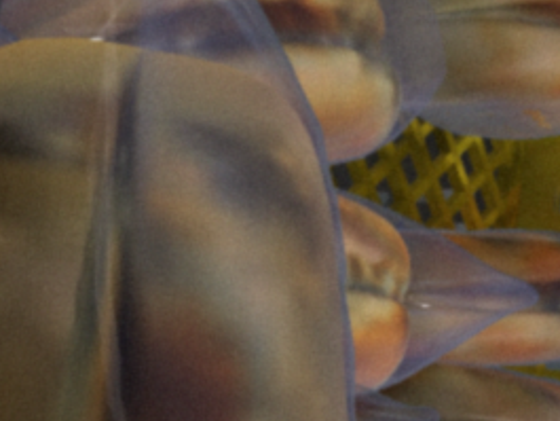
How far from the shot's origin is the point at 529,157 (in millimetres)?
511

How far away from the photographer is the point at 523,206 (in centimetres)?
50.7

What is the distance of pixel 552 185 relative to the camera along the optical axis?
50.0cm

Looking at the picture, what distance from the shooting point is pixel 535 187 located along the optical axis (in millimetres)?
505

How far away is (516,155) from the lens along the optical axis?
50.6 cm

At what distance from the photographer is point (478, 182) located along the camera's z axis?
1.580 ft
